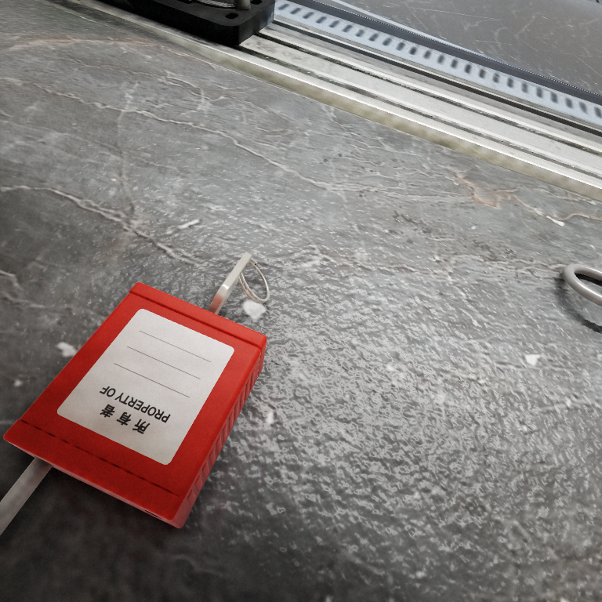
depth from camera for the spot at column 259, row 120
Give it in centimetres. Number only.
20.0
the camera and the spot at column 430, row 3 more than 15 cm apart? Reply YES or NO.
YES
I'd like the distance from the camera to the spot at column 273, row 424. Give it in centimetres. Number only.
10.7
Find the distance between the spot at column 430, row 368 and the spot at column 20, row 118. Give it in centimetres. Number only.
20.0
